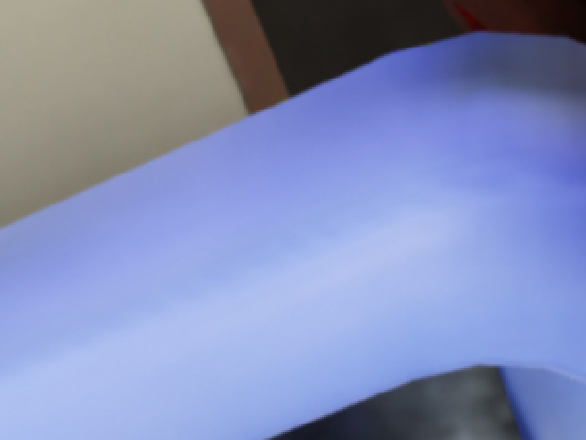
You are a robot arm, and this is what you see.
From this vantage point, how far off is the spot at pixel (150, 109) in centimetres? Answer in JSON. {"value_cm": 12.2}
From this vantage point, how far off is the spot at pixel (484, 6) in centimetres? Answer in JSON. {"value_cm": 61.1}
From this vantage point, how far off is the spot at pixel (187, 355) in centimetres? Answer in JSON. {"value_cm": 5.1}
